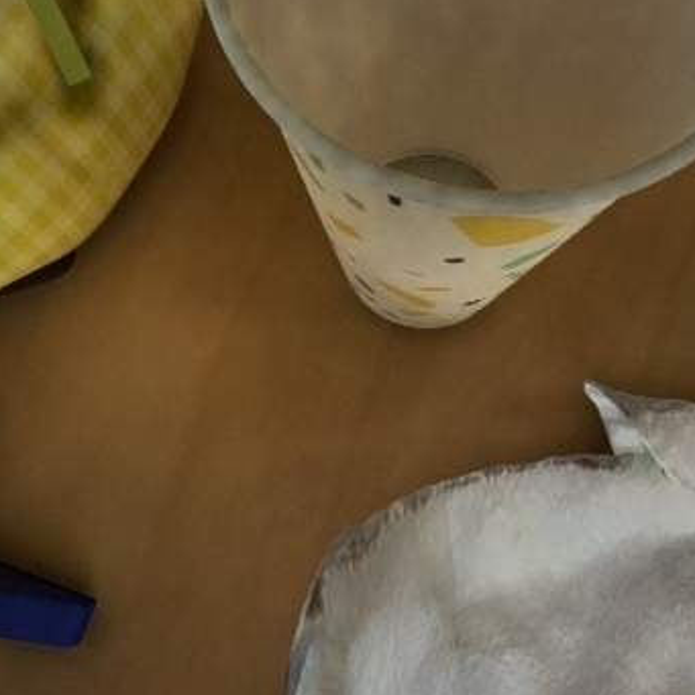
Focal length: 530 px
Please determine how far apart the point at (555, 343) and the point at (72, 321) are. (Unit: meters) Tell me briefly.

From the point at (555, 343) to the point at (72, 321) it is 0.166 metres.

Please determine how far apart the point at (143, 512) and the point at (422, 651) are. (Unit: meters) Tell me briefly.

From the point at (143, 512) to the point at (422, 651) it is 0.101 metres.

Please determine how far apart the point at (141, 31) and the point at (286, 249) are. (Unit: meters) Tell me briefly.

From the point at (141, 31) to the point at (286, 249) it is 0.073 metres.

